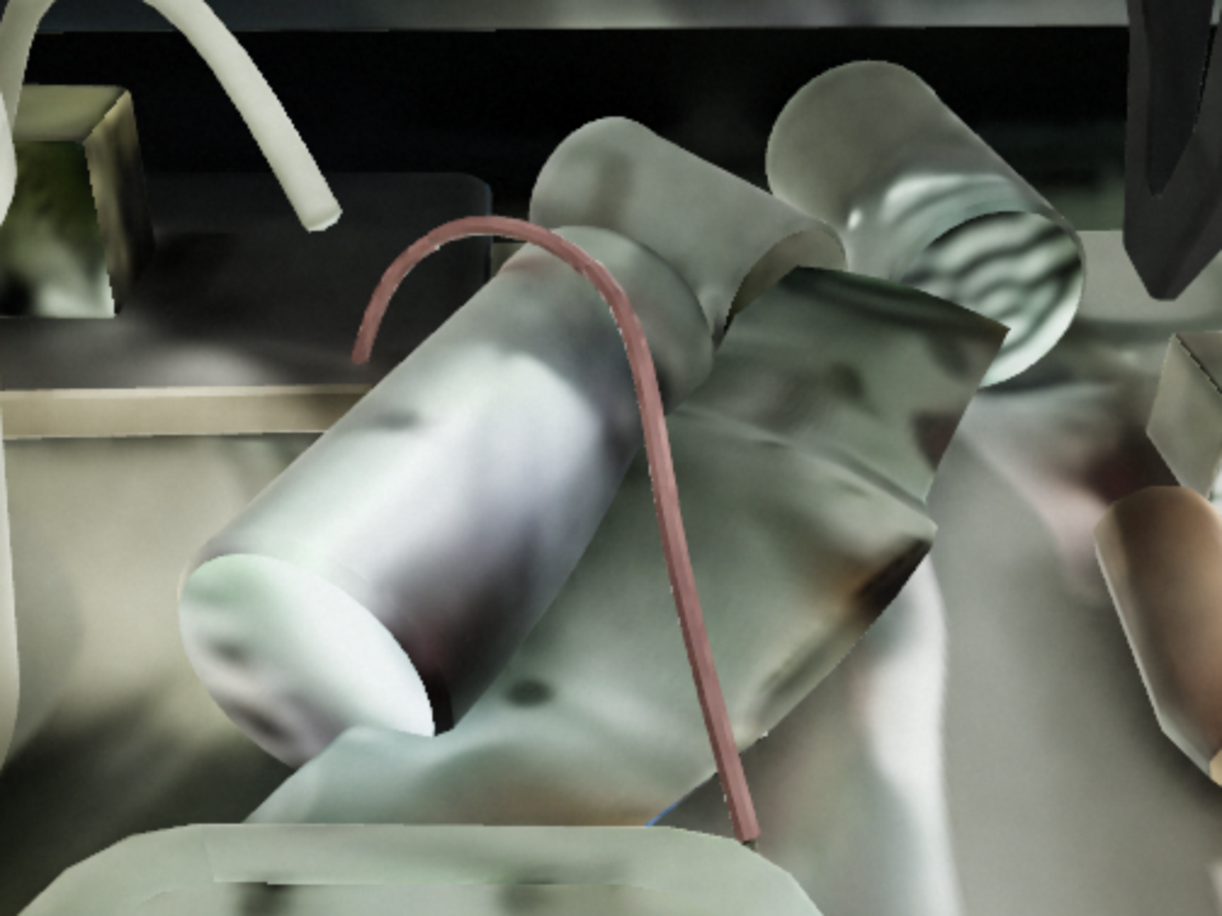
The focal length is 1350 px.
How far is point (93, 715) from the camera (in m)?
0.168
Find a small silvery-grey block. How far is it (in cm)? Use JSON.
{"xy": [1218, 394], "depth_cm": 20.4}
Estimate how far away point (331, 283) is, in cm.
24.3
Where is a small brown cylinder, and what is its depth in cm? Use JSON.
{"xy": [1201, 681], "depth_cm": 16.1}
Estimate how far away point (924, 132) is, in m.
0.241
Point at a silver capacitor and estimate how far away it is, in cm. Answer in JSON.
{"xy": [377, 518], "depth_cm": 14.7}
